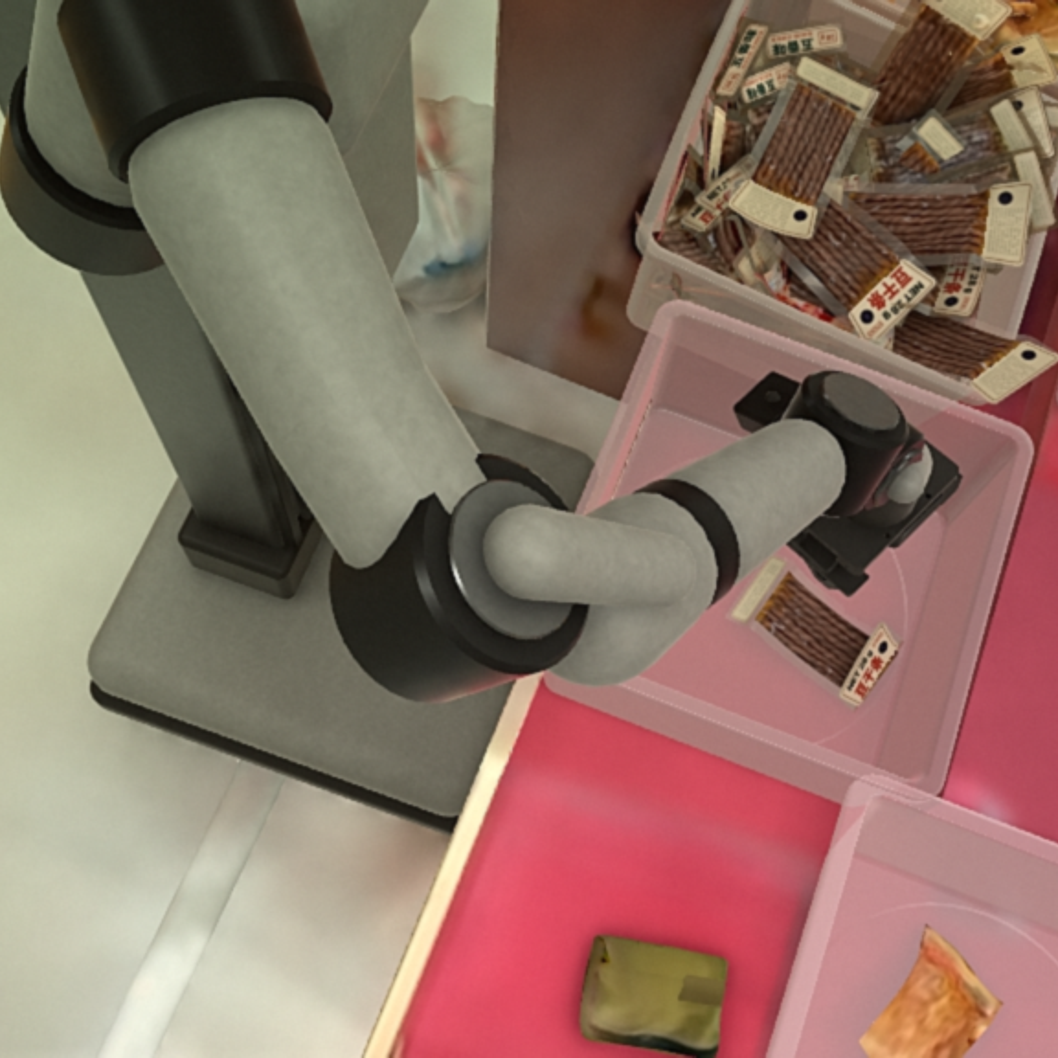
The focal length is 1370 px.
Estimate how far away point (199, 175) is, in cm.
48.9
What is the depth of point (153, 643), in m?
1.53
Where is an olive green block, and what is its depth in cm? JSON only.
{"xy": [649, 992], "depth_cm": 95.8}
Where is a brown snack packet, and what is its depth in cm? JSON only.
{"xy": [809, 112], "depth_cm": 107.9}
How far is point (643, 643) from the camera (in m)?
0.57
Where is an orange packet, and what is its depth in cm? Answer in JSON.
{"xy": [950, 998], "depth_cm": 97.4}
